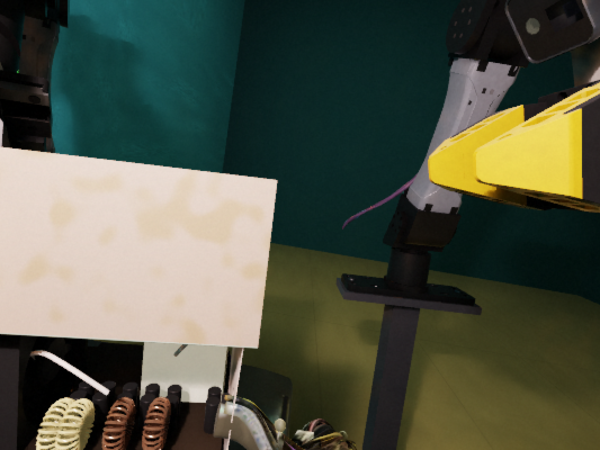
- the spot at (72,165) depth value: 142 mm
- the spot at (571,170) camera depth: 144 mm
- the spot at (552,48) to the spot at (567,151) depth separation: 53 mm
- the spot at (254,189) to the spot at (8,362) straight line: 154 mm
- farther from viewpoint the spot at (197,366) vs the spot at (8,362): the spot at (197,366)
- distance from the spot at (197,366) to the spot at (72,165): 157 mm
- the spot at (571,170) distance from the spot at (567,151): 8 mm
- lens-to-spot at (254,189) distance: 158 mm
